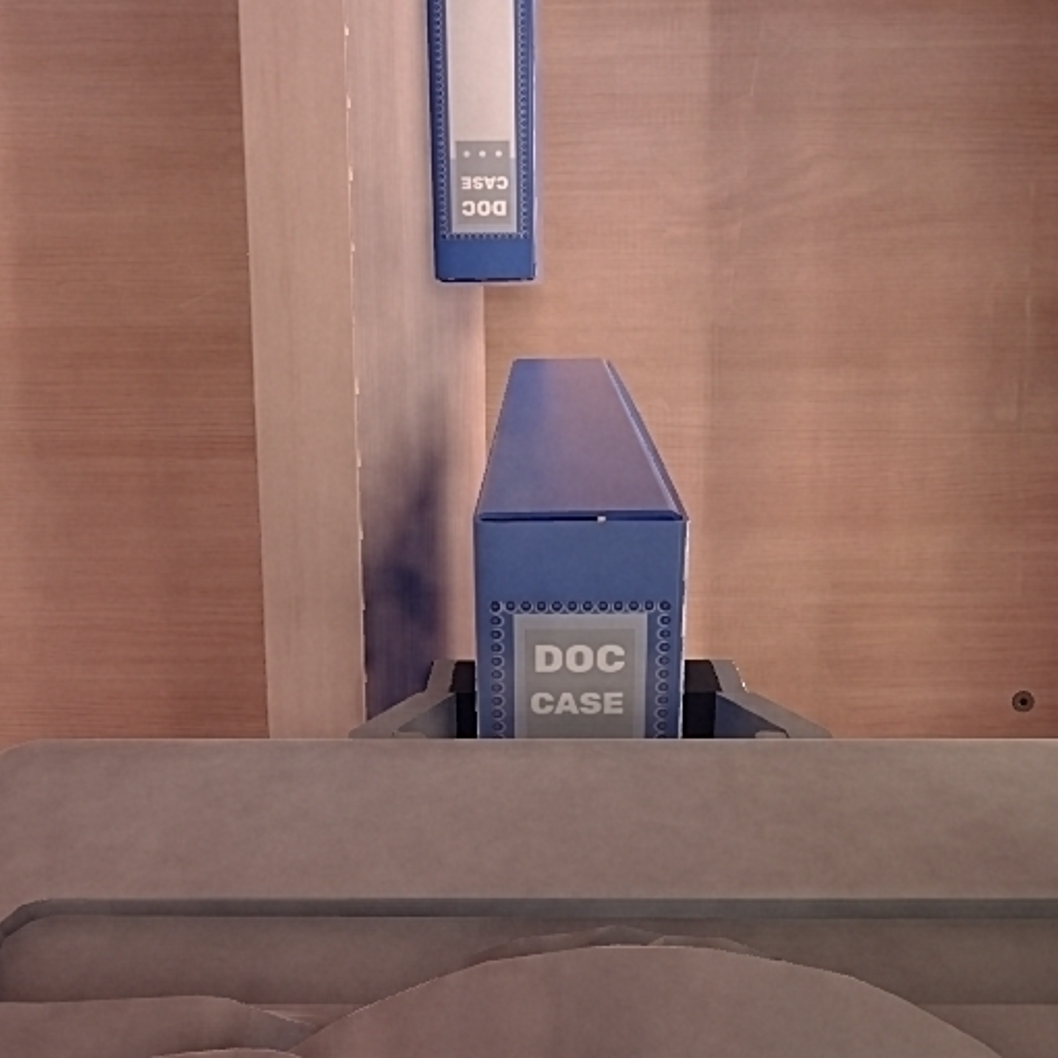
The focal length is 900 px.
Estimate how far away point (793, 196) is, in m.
0.563
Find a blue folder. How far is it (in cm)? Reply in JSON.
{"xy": [561, 604], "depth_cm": 15.8}
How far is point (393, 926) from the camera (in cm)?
10.8
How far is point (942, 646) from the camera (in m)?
0.593
